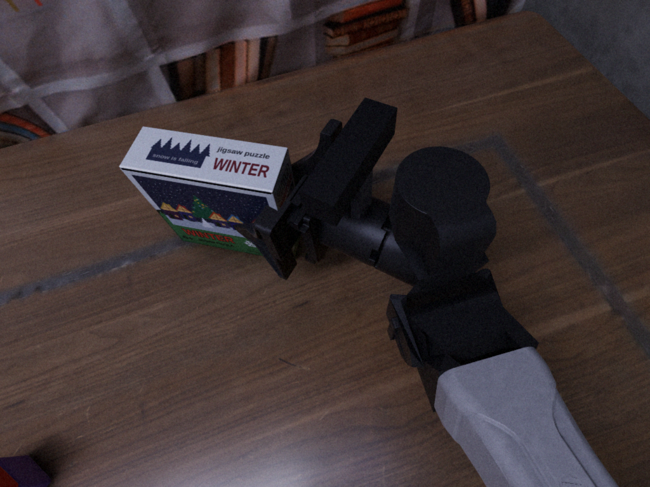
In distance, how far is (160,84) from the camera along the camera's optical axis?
0.57 metres

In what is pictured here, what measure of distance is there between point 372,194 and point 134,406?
0.38 m

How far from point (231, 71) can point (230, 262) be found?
1.112 feet

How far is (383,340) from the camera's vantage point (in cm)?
40.9

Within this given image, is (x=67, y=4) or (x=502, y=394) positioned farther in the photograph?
(x=67, y=4)

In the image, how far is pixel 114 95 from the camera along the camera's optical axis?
556mm

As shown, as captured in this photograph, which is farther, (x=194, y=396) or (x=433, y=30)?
(x=433, y=30)

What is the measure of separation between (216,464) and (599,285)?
18.53 inches

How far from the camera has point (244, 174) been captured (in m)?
0.33

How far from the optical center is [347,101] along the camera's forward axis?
58.1 centimetres

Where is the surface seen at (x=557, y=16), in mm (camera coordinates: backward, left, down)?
(-639, -411, -403)

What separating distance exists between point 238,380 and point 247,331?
0.05 meters

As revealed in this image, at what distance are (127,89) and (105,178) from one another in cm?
14.6

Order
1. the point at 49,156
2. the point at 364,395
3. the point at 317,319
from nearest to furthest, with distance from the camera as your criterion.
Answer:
1. the point at 364,395
2. the point at 317,319
3. the point at 49,156

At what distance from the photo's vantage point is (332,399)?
1.259 ft

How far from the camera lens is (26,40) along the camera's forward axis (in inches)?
18.22

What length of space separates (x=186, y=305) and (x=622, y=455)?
48.2 cm

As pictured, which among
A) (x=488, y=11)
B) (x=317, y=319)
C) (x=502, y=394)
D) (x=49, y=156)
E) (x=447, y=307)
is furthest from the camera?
(x=488, y=11)

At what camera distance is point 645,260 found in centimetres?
43.9

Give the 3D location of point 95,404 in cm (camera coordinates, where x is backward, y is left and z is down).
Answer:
(-39.1, 24.9, 17.5)

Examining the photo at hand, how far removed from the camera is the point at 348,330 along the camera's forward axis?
416mm

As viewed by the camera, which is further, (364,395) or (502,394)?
(364,395)

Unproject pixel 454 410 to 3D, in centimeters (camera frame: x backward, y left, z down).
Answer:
(-21.3, -7.7, 9.9)
